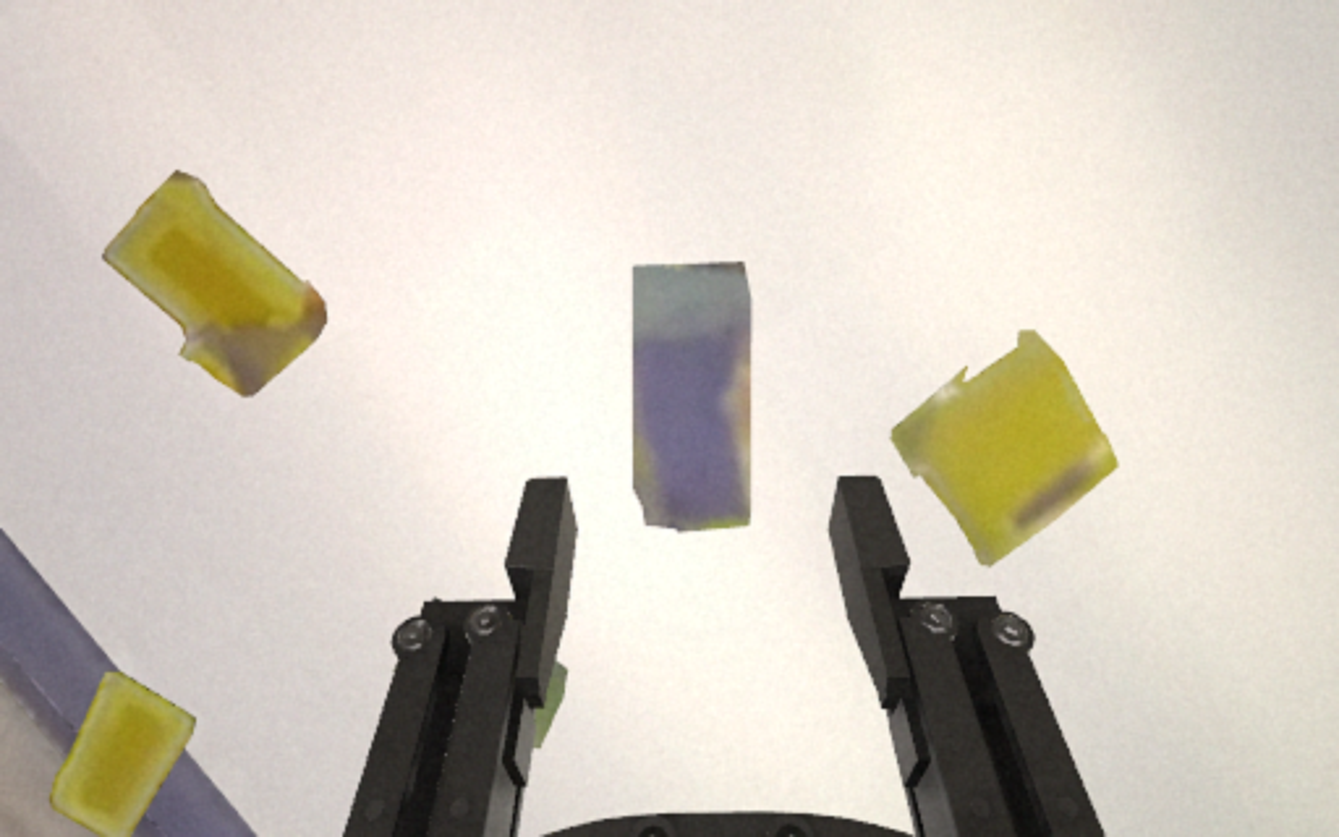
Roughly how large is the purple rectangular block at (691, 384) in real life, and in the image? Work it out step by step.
True span ≈ 5.6 cm
Edges: (691, 264), (691, 530)
Span in the image = 530 − 264 = 266 px
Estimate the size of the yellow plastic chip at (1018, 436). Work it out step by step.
True span ≈ 3.7 cm
Edges: (939, 499), (1079, 390)
Span in the image = √((1079 − 939)² + (499 − 390)²) = 177 px
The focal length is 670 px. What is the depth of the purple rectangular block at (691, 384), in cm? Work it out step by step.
Distance = focal length × true span ÷ span in the image = 670 × 5.6 ÷ 266 = 14.1 cm
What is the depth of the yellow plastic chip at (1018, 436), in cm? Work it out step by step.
Distance = focal length × true span ÷ span in the image = 670 × 3.7 ÷ 177 = 14.0 cm
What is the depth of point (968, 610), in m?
0.103
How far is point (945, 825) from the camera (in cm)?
8.3
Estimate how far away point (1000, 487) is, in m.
0.144
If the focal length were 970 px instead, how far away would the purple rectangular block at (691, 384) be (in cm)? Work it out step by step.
Distance = focal length × true span ÷ span in the image = 970 × 5.6 ÷ 266 = 20.4 cm
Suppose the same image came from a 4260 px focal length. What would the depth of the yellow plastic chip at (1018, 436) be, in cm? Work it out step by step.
Distance = focal length × true span ÷ span in the image = 4260 × 3.7 ÷ 177 = 89.1 cm
